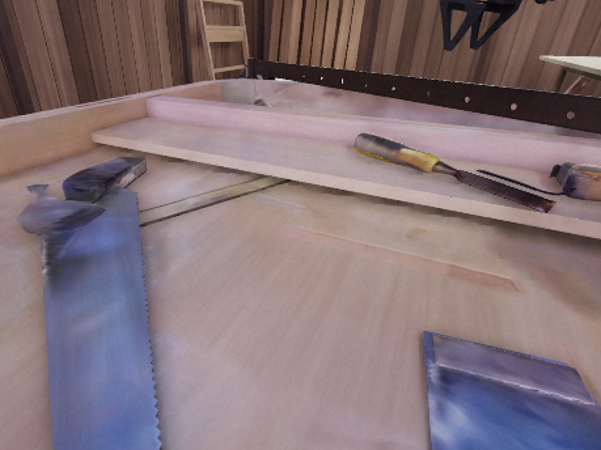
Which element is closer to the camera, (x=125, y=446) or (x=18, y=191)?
(x=125, y=446)

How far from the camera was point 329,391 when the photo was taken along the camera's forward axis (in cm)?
22.8

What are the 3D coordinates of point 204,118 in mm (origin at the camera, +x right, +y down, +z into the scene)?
(-207, -225, 671)

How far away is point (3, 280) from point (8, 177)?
30.0 cm

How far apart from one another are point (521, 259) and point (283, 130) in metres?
0.410

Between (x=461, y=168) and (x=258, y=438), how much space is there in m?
0.457

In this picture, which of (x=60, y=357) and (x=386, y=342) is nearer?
(x=60, y=357)

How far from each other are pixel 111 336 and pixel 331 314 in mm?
170

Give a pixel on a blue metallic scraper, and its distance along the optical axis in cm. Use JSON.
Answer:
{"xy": [502, 417], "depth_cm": 22.6}

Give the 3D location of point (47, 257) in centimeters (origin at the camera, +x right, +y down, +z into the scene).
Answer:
(-24.9, 3.0, 29.7)

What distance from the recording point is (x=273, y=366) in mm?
238

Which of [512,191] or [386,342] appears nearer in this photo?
[386,342]

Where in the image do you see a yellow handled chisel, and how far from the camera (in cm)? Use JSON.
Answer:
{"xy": [384, 144], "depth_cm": 51.1}

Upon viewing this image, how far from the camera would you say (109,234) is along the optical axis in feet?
1.112

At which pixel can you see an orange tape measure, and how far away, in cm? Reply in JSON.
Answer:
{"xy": [572, 177], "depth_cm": 44.1}

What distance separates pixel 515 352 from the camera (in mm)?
269

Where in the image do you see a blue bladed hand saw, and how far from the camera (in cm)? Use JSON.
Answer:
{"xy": [110, 437], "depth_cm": 17.9}

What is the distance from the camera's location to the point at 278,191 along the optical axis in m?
0.490

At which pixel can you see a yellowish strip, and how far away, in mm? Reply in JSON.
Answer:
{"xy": [267, 182], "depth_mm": 510}

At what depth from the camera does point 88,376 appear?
205 mm

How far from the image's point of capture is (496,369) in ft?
0.831

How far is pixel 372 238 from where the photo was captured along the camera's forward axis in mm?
397
